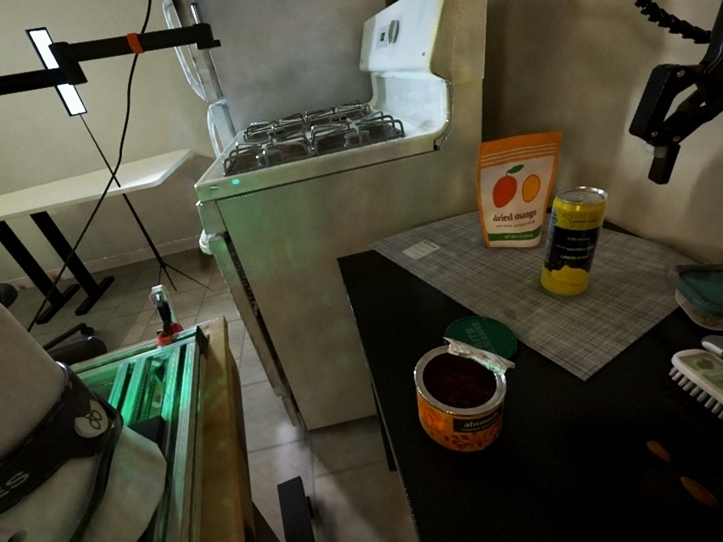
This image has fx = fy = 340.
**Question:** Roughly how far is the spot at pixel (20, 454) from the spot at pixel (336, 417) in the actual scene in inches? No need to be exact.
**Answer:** 41 inches.

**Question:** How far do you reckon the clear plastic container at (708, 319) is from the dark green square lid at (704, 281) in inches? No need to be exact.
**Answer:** 2 inches.

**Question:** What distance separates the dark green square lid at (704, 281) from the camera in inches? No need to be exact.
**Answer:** 17 inches.

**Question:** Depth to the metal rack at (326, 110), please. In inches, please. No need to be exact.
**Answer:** 46 inches.

